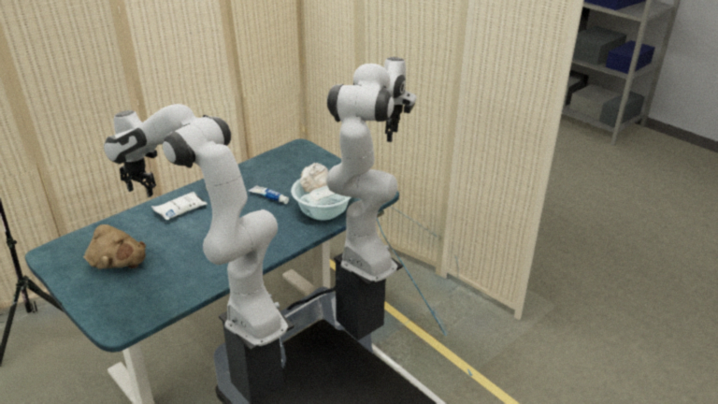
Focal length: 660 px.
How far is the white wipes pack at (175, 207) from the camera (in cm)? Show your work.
True span: about 19.6 cm
Edge pixels: (159, 213), (201, 198)
Apparent span = sqrt((201 - 159)^2 + (213 - 198)^2) = 45 px
Depth = focal length * true span / apparent span = 660 * 19.6 / 45 = 287.5 cm
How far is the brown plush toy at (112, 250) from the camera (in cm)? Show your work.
True span: about 20.1 cm
Edge pixels: (90, 241), (140, 262)
Apparent span = sqrt((140 - 90)^2 + (262 - 241)^2) = 54 px
Depth = focal length * true span / apparent span = 660 * 20.1 / 54 = 245.7 cm
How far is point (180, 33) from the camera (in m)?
3.086
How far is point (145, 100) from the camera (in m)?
3.183
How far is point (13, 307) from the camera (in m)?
3.035
